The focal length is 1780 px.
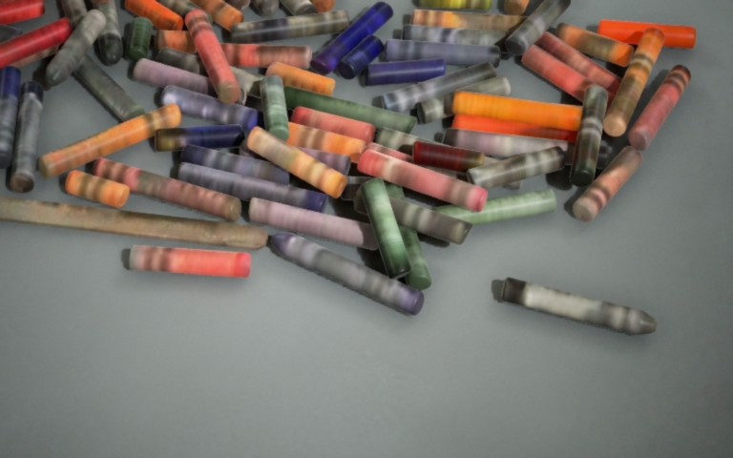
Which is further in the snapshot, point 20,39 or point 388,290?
point 20,39

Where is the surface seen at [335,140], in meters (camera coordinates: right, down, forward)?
(-0.011, -0.031, 0.618)

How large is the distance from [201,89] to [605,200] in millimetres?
148

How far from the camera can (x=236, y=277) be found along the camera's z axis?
587mm

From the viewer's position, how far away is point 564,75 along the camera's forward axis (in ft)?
2.111

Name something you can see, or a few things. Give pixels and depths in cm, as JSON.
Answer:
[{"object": "dark blue crayon", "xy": [197, 136], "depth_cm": 61.8}, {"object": "wooden stick", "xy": [114, 220], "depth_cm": 59.8}, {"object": "dull red crayon", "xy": [186, 192], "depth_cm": 60.0}, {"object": "orange crayon", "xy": [79, 150], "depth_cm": 61.1}, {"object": "grey-green crayon", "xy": [270, 82], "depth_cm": 62.5}, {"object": "grey crayon", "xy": [488, 176], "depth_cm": 59.9}]

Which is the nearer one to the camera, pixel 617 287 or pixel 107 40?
pixel 617 287

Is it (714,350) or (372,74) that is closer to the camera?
(714,350)

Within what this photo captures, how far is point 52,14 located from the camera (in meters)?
0.668

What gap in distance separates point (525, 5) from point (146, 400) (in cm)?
22.2

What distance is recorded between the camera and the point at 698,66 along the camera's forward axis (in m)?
0.660

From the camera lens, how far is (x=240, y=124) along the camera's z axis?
24.64 inches

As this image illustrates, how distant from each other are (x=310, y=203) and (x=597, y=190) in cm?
9.8

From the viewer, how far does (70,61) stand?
631 mm

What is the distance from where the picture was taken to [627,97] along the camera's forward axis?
0.625m

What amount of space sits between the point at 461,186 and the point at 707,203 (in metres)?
0.088

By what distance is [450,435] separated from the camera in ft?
1.796

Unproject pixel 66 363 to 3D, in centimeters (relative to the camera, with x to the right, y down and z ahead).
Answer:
(-9.4, 4.2, 56.1)
